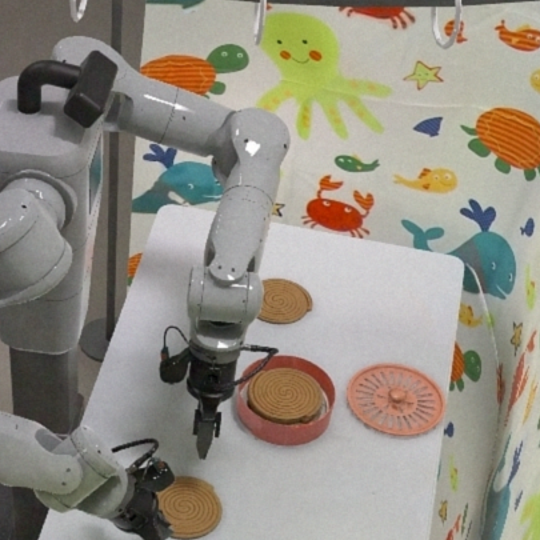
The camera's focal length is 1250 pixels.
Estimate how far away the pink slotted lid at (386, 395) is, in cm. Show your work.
Physical size ≈ 16.3 cm
Endpoints: (348, 383), (443, 415)
Size in pixels = √((443 − 348)² + (415 − 383)²) = 100 px
Distance = focal length × physical size / size in pixels = 1250 × 16.3 / 100 = 203.8 cm
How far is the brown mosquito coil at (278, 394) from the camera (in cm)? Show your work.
Physical size ≈ 12.3 cm
Endpoints: (247, 394), (322, 394)
Size in pixels = 322 − 247 = 75 px
Distance = focal length × physical size / size in pixels = 1250 × 12.3 / 75 = 205.0 cm
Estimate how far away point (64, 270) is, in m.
1.67
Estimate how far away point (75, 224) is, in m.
1.78
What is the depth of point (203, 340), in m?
1.80
